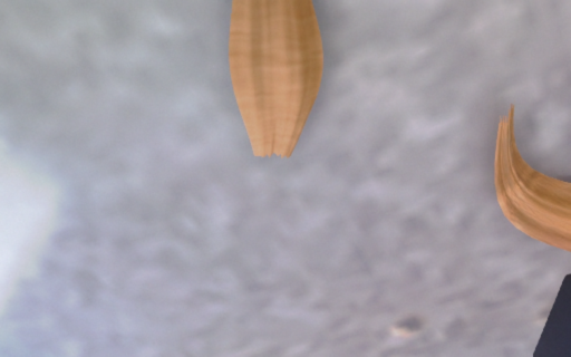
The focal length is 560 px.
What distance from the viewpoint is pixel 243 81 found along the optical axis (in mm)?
176

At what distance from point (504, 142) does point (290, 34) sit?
83 millimetres

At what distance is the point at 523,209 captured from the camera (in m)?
0.210

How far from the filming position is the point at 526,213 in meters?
0.211

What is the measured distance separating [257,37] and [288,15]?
1.2 centimetres

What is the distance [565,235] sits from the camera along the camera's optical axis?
0.716ft

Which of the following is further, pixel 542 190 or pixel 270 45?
pixel 542 190

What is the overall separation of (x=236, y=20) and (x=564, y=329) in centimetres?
12.2

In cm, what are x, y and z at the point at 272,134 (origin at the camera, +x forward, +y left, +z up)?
(19.1, 0.4, 1.5)

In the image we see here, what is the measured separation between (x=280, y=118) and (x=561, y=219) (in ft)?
0.376

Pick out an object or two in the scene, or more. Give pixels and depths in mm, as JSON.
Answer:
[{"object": "tan husk", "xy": [289, 93], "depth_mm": 175}]

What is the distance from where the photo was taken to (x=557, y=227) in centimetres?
21.5

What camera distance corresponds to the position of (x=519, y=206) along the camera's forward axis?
0.209 metres

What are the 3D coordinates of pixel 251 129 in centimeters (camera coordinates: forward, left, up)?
(19.0, 1.2, 1.7)

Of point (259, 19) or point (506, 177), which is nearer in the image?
point (259, 19)

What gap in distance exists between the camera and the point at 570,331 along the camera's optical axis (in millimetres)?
79

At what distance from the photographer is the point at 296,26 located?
0.164m

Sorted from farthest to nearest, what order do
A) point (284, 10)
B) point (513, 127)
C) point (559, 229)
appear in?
point (559, 229), point (513, 127), point (284, 10)
